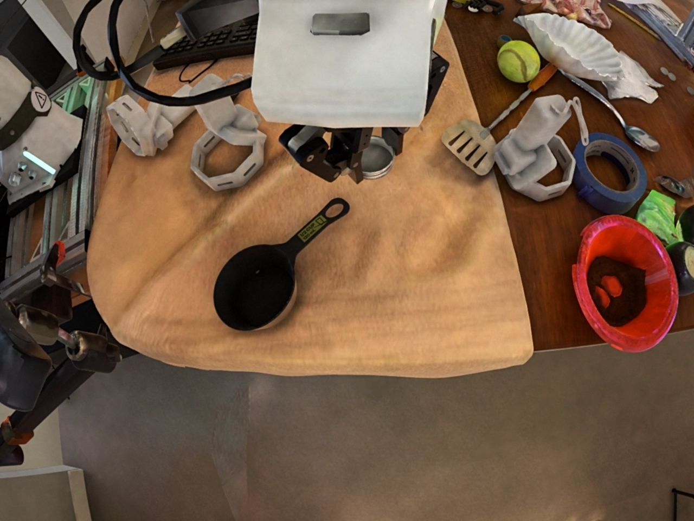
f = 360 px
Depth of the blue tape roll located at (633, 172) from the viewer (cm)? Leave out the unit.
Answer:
35.4
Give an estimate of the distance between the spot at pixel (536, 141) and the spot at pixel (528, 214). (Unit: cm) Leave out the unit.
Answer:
8.8
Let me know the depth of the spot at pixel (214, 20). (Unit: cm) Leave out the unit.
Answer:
16.5
